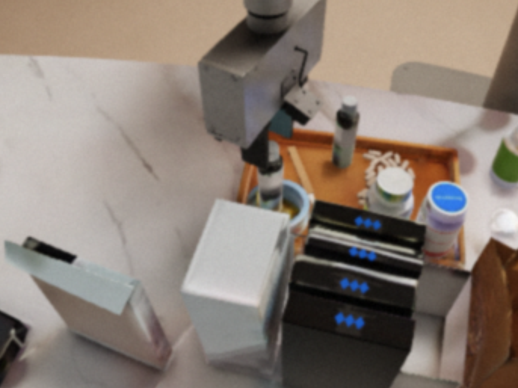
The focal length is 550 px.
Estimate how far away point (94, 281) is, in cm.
40.5
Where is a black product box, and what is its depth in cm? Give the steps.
Pixel: (325, 366)
Opposite edges: (281, 337), (402, 366)
Apparent size = sqrt((402 - 281)**2 + (366 - 337)**2) = 124 px
Physical size ~ 10.4 cm
Depth = focal length * physical size / apparent size = 550 * 10.4 / 124 = 46.1 cm
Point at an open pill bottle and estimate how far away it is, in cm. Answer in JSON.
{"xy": [512, 154], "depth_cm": 68.2}
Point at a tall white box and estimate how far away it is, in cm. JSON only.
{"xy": [239, 301], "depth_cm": 41.1}
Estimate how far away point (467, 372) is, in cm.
54.8
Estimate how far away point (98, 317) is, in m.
0.48
